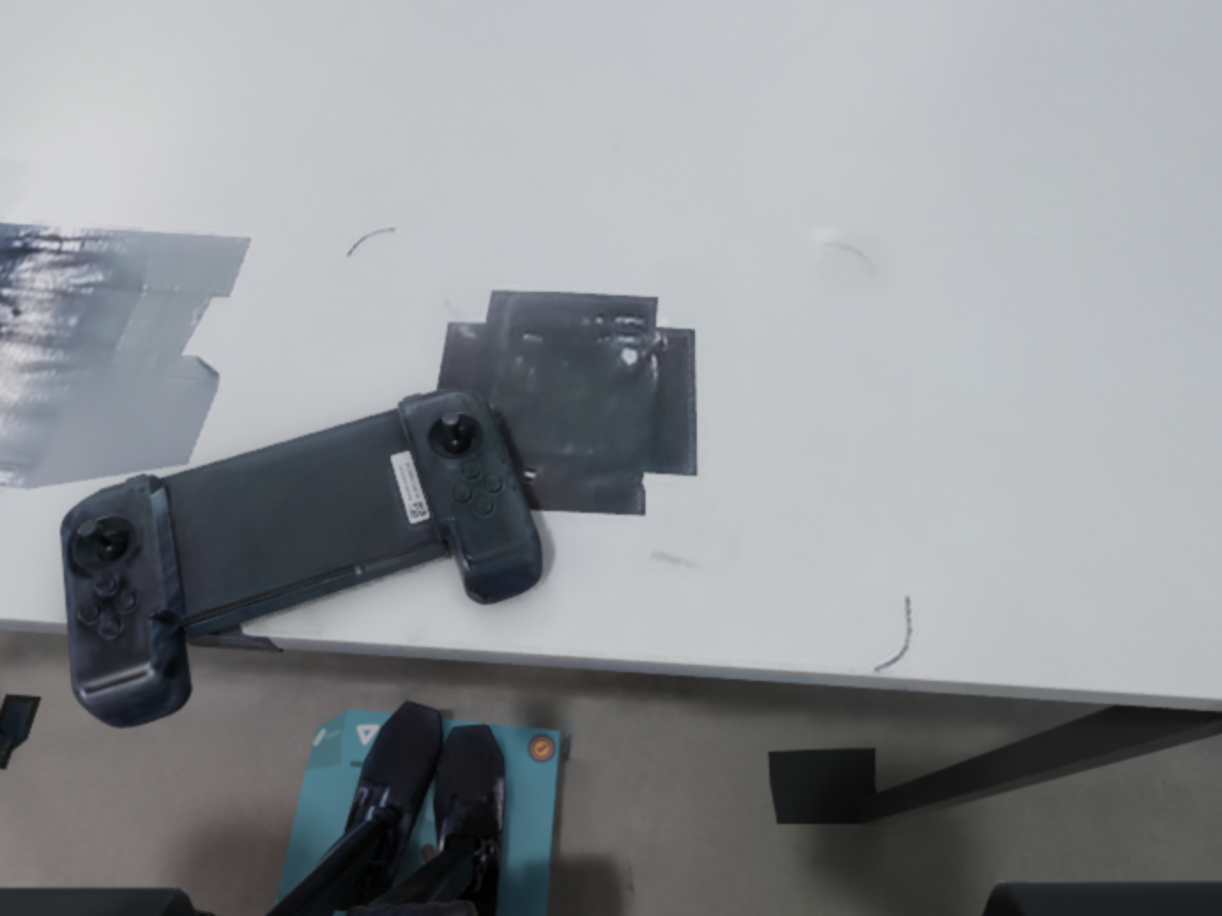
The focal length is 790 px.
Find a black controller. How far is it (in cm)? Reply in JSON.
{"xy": [287, 499], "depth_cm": 41.0}
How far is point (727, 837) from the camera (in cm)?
105.1
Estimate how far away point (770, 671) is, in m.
0.386
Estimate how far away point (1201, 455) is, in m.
0.441
